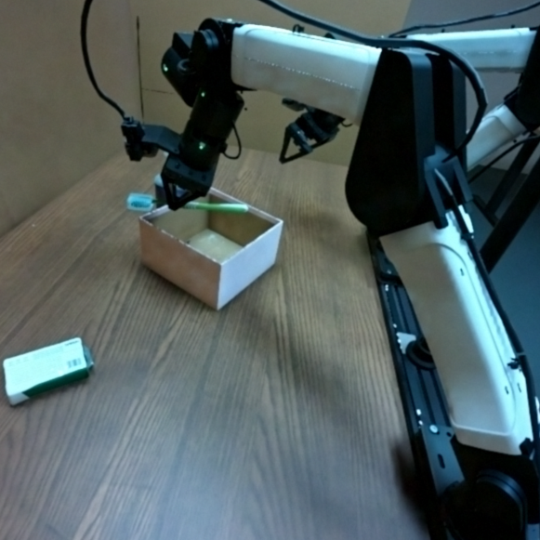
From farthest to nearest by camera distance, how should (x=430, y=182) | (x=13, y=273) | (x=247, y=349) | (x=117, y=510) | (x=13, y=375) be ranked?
(x=13, y=273) → (x=247, y=349) → (x=13, y=375) → (x=117, y=510) → (x=430, y=182)

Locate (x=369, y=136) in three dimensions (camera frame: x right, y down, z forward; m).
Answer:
(0.074, -0.100, 0.255)

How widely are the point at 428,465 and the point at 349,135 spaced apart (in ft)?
3.344

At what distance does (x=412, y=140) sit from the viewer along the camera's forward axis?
0.767 feet

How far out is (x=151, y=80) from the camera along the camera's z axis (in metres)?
1.099

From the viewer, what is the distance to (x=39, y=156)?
2.326ft

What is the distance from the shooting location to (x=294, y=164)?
1.168m

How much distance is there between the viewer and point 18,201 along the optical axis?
674 mm

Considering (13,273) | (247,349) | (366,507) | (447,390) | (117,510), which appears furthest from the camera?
(13,273)

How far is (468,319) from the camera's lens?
270 mm

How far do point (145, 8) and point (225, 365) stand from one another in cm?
105.6

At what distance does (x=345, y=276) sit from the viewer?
724 mm

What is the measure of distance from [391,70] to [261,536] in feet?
1.437

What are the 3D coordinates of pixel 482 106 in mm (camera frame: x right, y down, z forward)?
(150, -116, 241)

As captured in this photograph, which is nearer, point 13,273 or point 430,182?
point 430,182

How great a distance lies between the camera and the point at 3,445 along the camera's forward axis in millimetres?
387

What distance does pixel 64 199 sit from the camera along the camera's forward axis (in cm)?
78.4

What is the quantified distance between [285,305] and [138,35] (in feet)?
3.166

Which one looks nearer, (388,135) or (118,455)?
(388,135)

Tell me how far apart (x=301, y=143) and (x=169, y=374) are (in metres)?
0.477

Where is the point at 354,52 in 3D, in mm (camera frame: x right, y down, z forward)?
(66, -170, 265)

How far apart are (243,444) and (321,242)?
1.639 feet

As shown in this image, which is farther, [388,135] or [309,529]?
[309,529]
